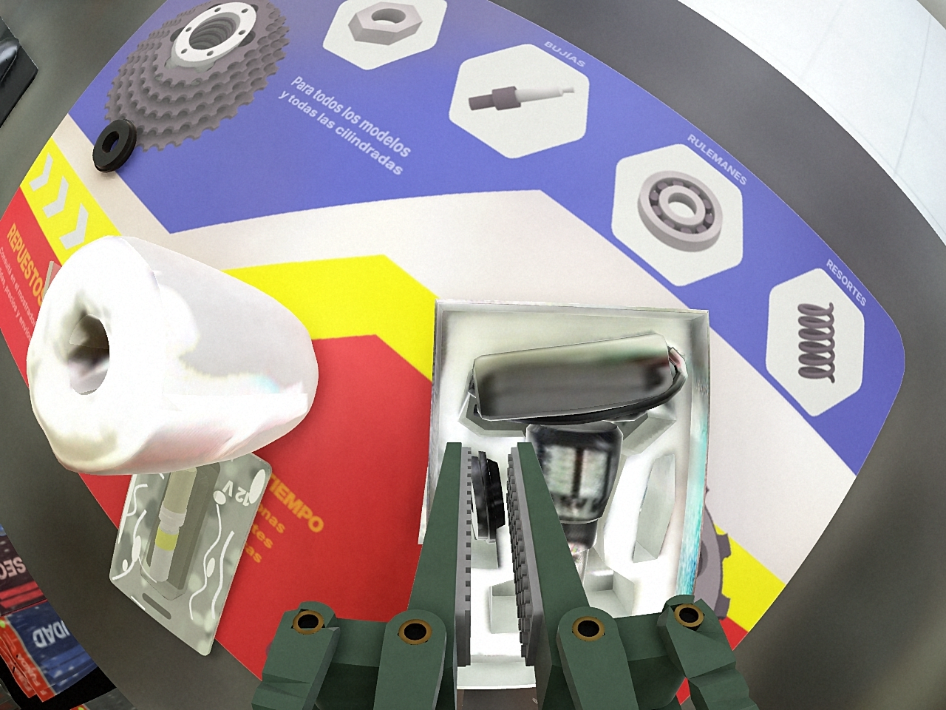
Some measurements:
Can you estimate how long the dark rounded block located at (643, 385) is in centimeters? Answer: around 7.7 cm
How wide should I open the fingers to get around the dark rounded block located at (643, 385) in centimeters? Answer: around 2.8 cm
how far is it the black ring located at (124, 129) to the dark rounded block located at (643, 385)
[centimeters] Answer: around 34.3 cm
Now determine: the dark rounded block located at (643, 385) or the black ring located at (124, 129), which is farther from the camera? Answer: the black ring
